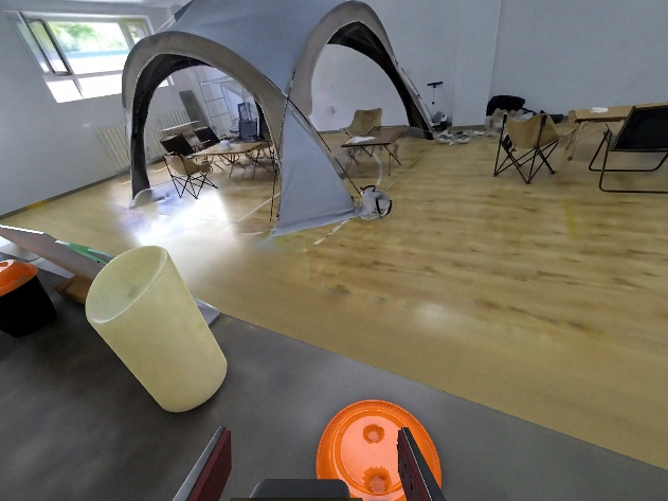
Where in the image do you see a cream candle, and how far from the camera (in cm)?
[147, 296], 20.9 cm

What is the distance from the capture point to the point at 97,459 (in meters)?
0.244

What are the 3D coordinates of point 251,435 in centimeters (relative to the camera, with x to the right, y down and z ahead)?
(-7.2, 16.1, 24.4)

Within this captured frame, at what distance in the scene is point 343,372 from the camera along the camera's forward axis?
0.284 metres

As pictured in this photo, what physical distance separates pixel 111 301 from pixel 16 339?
32.8 centimetres

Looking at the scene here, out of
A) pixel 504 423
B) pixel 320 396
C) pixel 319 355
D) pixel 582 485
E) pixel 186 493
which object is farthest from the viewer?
pixel 319 355

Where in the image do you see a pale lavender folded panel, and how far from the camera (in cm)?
[95,256], 27.1 cm

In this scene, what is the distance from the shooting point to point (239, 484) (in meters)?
0.216

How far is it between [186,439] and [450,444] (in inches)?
8.74

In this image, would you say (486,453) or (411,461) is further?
(486,453)

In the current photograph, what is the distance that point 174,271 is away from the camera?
0.234 m

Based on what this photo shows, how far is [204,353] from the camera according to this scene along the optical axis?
0.868 feet

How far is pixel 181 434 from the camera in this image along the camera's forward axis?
0.252m

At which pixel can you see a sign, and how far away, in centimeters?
(83, 280), 47.1 centimeters

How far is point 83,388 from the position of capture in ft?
1.013

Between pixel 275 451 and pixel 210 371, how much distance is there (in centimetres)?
9.6

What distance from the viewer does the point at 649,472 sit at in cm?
19.4

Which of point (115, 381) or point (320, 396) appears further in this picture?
point (115, 381)

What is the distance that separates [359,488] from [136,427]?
0.219 metres

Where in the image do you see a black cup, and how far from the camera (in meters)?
(33, 304), 0.393 meters

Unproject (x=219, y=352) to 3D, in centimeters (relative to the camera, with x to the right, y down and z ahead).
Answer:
(-12.0, 10.7, 29.4)
